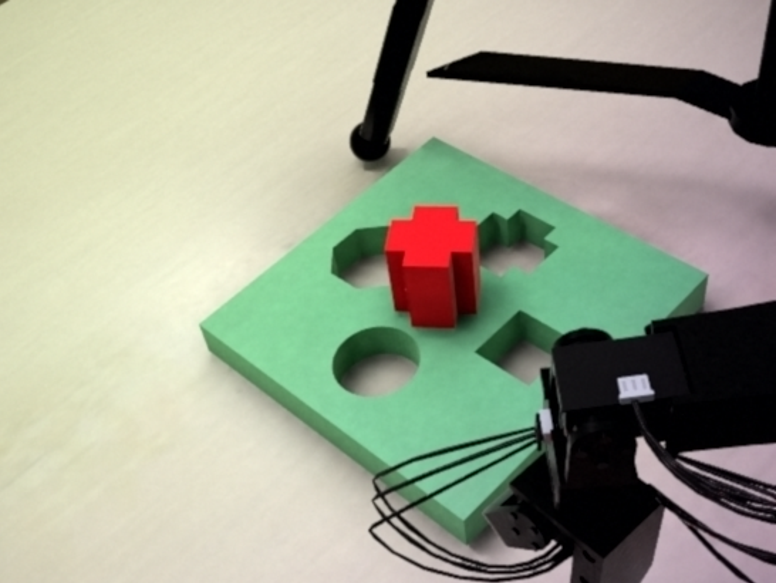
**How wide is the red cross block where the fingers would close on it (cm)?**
That'd be about 4.3 cm.

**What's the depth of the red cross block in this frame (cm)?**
48.6 cm.

